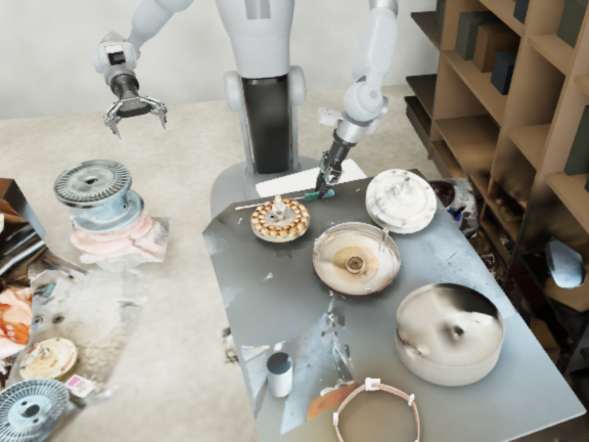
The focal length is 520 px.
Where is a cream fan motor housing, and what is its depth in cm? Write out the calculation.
Location: (403, 213)
Edges: (367, 187), (433, 215)
Span in the image = √((433 - 367)² + (215 - 187)²) = 72 px
Actual span ≈ 18.8 cm
Depth = focal length · actual span / span in the image = 520 · 18.8 / 72 = 135.8 cm
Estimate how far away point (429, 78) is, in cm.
307.5
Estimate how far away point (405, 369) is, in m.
1.04
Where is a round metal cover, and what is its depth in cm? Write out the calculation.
Location: (335, 263)
Edges: (312, 259), (400, 259)
Span in the image = 400 - 312 = 88 px
Actual span ≈ 20.9 cm
Depth = focal length · actual span / span in the image = 520 · 20.9 / 88 = 123.5 cm
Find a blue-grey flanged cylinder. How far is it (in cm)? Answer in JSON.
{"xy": [121, 178], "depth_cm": 207.2}
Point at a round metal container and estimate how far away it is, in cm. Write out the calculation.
Location: (427, 340)
Edges: (395, 319), (500, 349)
Span in the image = √((500 - 395)² + (349 - 319)²) = 109 px
Actual span ≈ 21.7 cm
Depth = focal length · actual span / span in the image = 520 · 21.7 / 109 = 103.5 cm
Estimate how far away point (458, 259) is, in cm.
127.8
